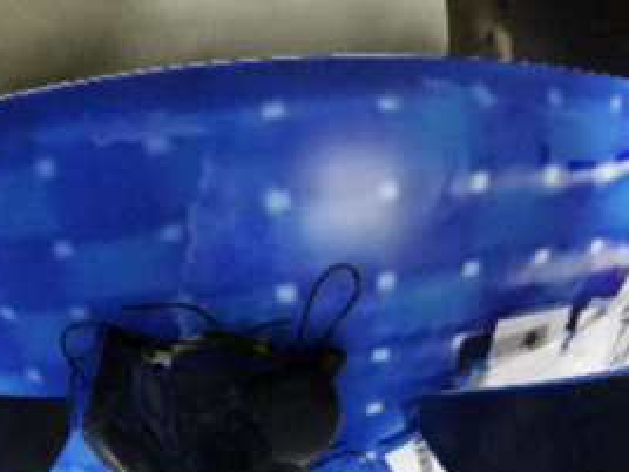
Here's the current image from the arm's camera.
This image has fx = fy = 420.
What distance separates the point at 245,461 from the camera?
A) 0.042 m
B) 0.020 m
C) 0.009 m
D) 0.089 m
D)
Give me the range from the camera to the point at 294,41.
A) 0.400 m
B) 0.162 m
C) 0.103 m
D) 0.254 m
C)
Distance between the point at 52,442 and the point at 24,62 please
A) 0.099 m
B) 0.048 m
C) 0.023 m
A)
Tell me how far into the scene the point at 130,433 sits, measured from the camera.
A) 0.087 m
B) 0.123 m
A)
Which sits in front relative to the camera, the point at 336,50 or the point at 52,442?
A) the point at 336,50
B) the point at 52,442
B)
From the camera, how far is the point at 430,414?
A) 0.044 m
B) 0.021 m
C) 0.093 m
C)
Compute the depth of the point at 24,62 in camera coordinates.
A) 0.061 m
B) 0.089 m
B)
